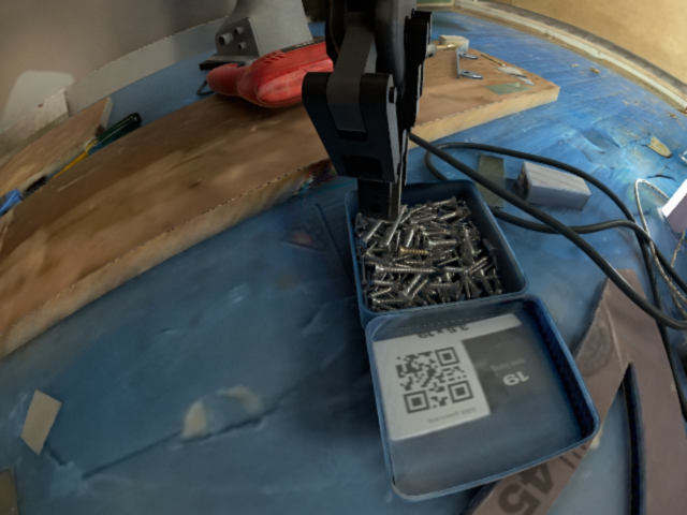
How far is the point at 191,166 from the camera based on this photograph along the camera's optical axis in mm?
261

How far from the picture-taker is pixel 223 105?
342 millimetres

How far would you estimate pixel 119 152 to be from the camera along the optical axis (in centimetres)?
30.7

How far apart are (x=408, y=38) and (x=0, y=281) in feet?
1.295

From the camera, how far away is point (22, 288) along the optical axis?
189 millimetres

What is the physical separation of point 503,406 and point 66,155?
1.918 ft

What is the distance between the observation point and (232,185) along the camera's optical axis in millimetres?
237

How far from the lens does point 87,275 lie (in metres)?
0.192

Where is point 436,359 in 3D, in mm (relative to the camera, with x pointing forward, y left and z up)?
(139, -42, -46)

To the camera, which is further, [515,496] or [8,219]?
[8,219]

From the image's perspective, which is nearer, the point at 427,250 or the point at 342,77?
the point at 342,77

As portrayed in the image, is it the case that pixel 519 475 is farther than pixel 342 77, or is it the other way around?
pixel 519 475

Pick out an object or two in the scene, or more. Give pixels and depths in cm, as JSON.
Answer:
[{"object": "grey metal bracket", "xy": [473, 76], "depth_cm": 34.5}, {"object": "dark grey cord", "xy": [570, 232], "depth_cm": 16.8}, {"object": "beige card scrap", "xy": [40, 413], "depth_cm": 14.3}]

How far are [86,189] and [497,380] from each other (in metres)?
0.391

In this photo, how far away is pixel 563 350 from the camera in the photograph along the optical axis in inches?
4.88

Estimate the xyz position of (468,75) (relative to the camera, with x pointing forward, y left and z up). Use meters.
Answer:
(0.345, -0.156, 0.228)

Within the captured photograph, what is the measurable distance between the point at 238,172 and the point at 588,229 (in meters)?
0.270

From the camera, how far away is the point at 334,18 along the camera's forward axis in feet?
0.273
